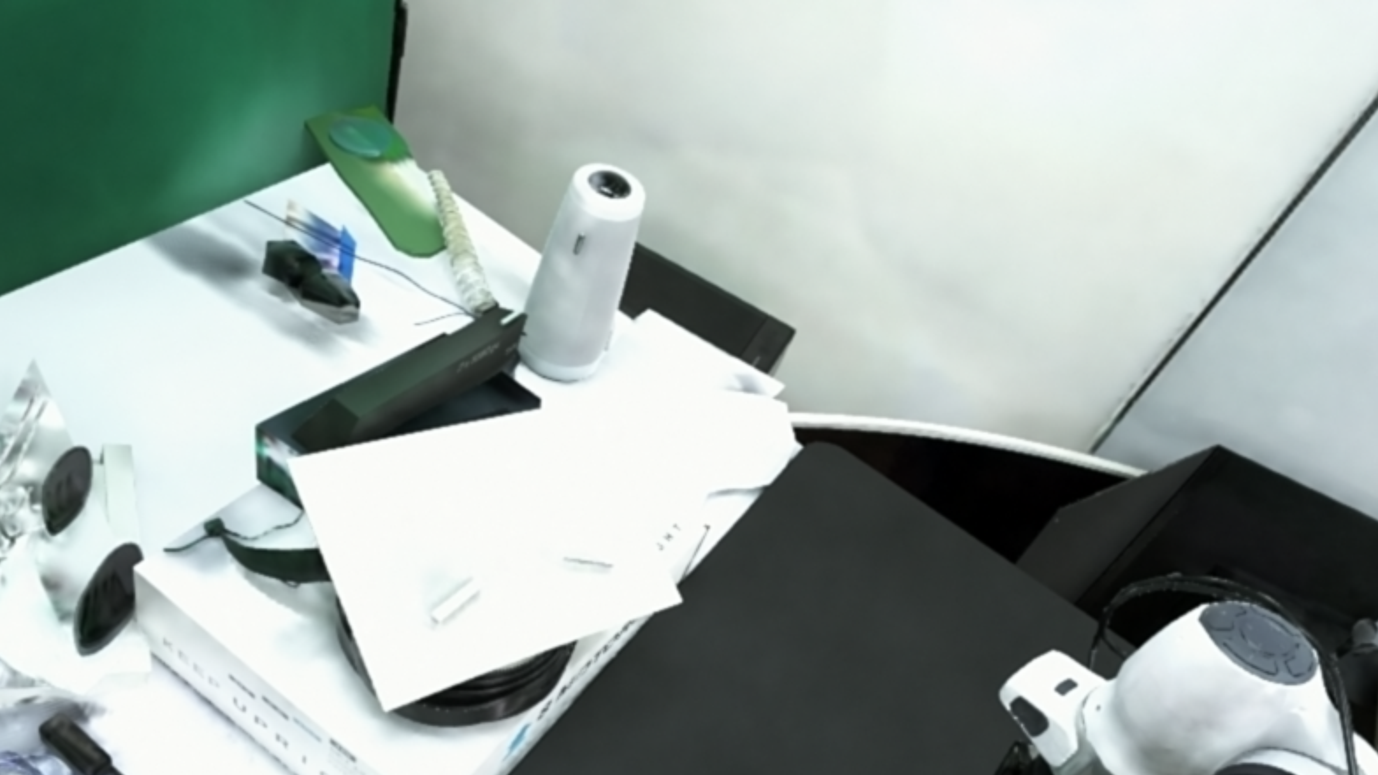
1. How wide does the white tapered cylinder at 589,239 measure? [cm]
10.1 cm or so.
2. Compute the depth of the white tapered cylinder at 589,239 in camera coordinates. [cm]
Roughly 125.7 cm from the viewpoint.
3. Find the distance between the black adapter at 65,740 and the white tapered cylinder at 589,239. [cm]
It comes to 70.1 cm.
